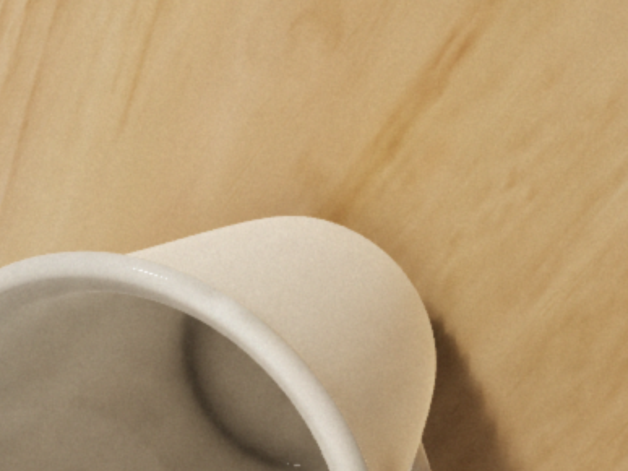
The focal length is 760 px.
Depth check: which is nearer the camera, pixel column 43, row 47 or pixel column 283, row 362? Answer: pixel column 283, row 362
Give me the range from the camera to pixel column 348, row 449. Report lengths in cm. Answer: 9.0 cm
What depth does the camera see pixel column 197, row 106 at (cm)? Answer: 20.8 cm
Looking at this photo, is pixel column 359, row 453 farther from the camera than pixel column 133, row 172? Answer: no
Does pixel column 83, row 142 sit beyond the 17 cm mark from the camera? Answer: yes
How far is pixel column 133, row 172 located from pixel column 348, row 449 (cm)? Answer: 14.6 cm
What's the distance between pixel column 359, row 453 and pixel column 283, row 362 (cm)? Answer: 1.4 cm
